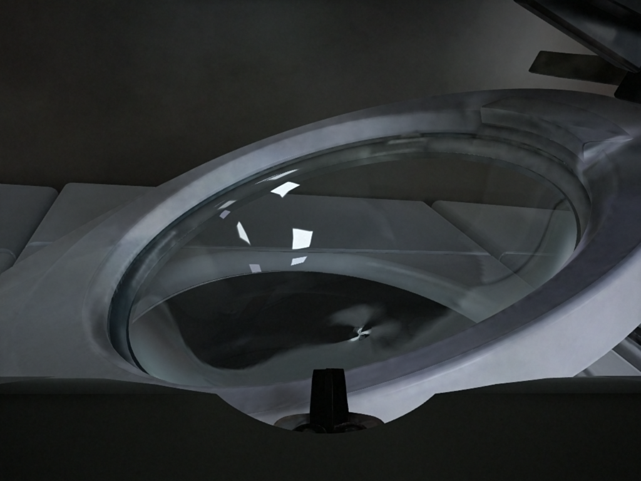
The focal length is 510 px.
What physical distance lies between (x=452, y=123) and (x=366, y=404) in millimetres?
393

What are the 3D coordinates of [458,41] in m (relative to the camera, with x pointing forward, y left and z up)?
(1.002, -0.272, 0.392)

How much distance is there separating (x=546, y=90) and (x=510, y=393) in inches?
21.60

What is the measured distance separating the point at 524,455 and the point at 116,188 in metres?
0.927

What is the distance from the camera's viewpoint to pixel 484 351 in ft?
0.746

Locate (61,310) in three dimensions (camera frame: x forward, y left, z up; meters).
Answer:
(0.387, 0.197, -0.054)

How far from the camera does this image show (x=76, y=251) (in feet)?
1.571

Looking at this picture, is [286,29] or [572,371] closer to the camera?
[572,371]

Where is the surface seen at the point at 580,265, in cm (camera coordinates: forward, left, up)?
(26.1, -13.4, -1.3)

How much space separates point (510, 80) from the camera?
1.063m

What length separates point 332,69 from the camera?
96.4cm

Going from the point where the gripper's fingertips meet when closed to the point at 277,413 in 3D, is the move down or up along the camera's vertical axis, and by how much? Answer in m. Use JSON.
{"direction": "down", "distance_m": 0.020}

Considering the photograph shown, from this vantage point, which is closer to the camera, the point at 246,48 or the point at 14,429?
the point at 14,429

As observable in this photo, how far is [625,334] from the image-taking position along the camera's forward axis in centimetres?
25.8

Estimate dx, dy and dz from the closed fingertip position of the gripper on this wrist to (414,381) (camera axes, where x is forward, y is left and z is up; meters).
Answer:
(0.031, -0.039, -0.005)

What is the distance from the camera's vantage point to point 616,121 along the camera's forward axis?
0.399m

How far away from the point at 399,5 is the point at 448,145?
52.6 cm

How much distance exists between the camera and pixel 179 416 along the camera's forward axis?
0.055ft

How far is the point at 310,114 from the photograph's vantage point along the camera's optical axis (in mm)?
987

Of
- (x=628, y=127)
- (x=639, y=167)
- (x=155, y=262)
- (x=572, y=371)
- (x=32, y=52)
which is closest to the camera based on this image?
(x=572, y=371)

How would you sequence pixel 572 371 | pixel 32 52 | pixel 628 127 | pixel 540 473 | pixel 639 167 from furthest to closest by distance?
1. pixel 32 52
2. pixel 628 127
3. pixel 639 167
4. pixel 572 371
5. pixel 540 473

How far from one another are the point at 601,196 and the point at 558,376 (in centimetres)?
14.9

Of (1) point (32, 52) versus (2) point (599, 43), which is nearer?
(2) point (599, 43)

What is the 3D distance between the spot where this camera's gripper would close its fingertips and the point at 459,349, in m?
0.072

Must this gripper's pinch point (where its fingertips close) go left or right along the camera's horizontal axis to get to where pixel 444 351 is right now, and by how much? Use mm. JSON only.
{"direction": "right", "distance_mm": 54}

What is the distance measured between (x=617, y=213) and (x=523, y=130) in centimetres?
19.7

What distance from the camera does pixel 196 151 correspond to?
0.962 m
